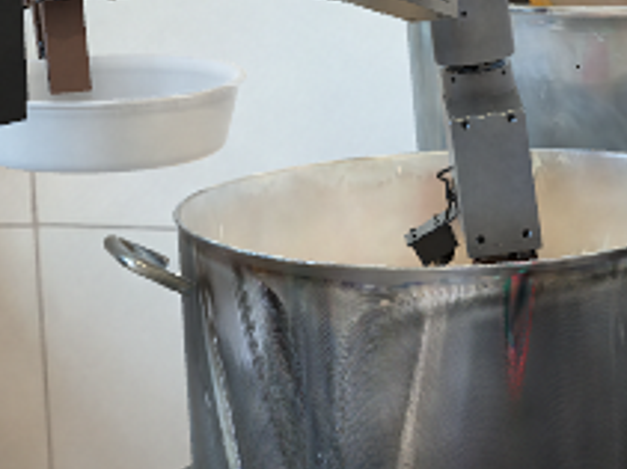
distance camera to the white bowl at 147,108 (feet)	10.2
distance the surface at 450,325 to the white bowl at 147,108 (feet)	0.9
depth of the surface at 476,322 (feet)	9.6
measured depth of the surface at 307,280 (feet)	9.6
